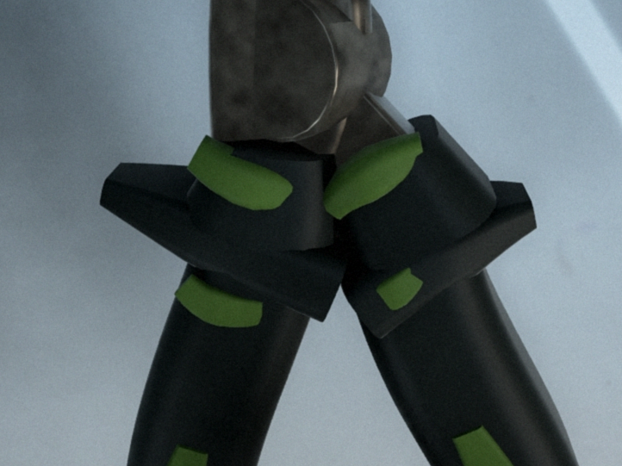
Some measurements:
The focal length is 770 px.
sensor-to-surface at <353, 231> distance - 3 inches
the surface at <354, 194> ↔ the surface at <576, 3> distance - 3 inches
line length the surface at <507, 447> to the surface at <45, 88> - 3 inches
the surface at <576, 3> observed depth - 4 inches
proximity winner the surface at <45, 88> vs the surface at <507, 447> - The surface at <507, 447>
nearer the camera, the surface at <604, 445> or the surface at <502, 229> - The surface at <502, 229>
